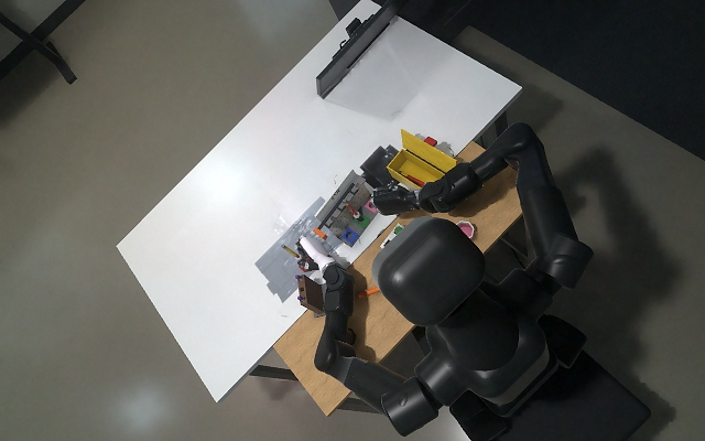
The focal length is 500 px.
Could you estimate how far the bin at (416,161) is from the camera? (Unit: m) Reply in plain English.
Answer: Close to 1.58 m.
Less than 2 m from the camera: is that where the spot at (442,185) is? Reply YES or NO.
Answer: YES
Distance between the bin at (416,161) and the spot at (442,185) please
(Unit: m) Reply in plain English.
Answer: About 0.33 m apart.
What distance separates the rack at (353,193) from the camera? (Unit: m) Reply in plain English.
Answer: 1.47 m or so.
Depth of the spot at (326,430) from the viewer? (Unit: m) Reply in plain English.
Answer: Depth: 2.14 m.
